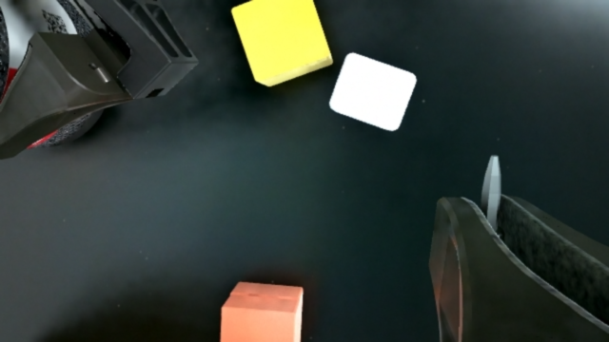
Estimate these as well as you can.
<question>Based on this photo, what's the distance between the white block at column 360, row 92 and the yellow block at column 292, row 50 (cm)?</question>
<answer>3.5 centimeters</answer>
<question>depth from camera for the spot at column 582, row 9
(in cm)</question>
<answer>23.2 centimeters</answer>
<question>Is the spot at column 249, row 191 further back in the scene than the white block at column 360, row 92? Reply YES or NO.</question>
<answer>YES</answer>
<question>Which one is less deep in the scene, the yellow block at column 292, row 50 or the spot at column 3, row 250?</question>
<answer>The yellow block at column 292, row 50</answer>
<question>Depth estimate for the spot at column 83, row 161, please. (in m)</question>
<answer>0.263 meters</answer>
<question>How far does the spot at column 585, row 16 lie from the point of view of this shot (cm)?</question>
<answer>23.2 centimeters</answer>
